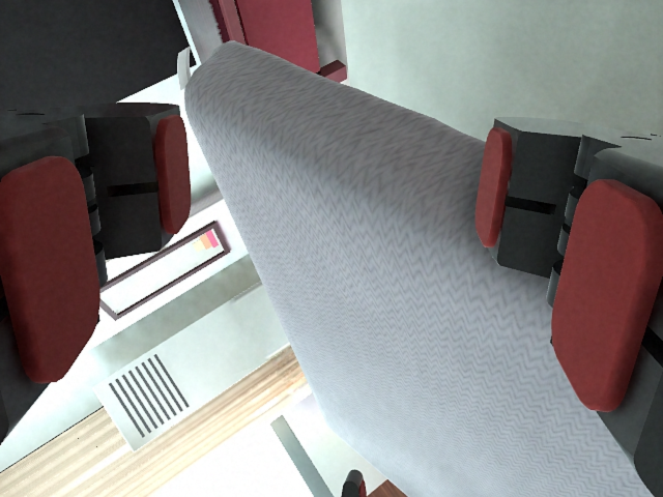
From the viewpoint of this photo, the spot at pixel [200, 144] is 27.7 centimeters away.
The camera sees the spot at pixel [377, 218] at a depth of 19.7 centimeters.
Of the spot at pixel [342, 330] and the spot at pixel [557, 137], the one sitting further away is the spot at pixel [342, 330].
The range from the camera to the spot at pixel [498, 356] is 20.5 centimeters.
The spot at pixel [84, 334] sits 8.5 centimeters from the camera.
In this image, the depth of the spot at pixel [577, 214] is roughly 8.3 centimeters.
